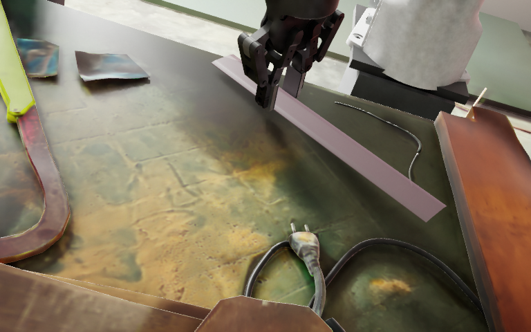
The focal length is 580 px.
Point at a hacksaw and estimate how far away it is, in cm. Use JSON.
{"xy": [53, 209], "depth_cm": 45.3}
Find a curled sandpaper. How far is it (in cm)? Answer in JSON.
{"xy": [95, 70], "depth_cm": 61.6}
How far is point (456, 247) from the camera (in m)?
0.563
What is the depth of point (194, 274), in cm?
45.2
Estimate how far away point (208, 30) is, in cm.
233.3
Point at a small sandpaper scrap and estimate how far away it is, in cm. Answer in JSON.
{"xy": [34, 56], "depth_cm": 61.3}
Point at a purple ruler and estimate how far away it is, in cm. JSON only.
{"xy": [398, 189], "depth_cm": 56.8}
